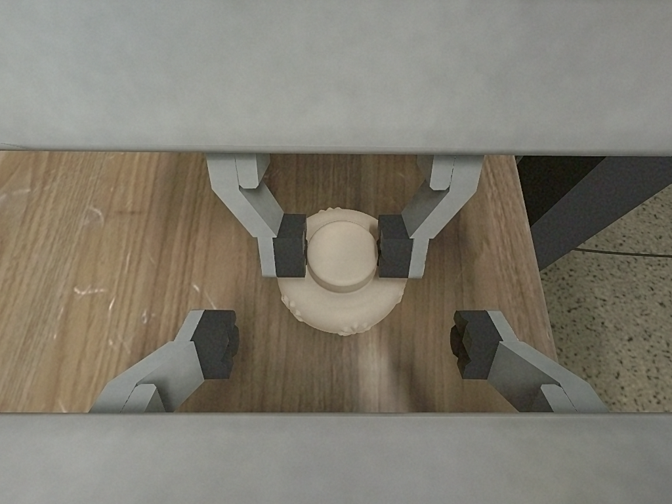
Please tell me whether pixel <350, 316> or pixel <211, 167> is farther from the camera. Answer: pixel <350, 316>
Please tell me whether pixel <529, 35> or pixel <253, 178> is farther from the camera. Answer: pixel <253, 178>
Please tell me whether pixel <574, 438> or pixel <235, 191> is farther from the camera. Answer: pixel <235, 191>
Along the viewing direction, how far away is pixel <614, 97>? In m, please. Answer: 0.084 m
Pixel <235, 191> is how far from pixel <574, 438>? In m, please. Answer: 0.101 m
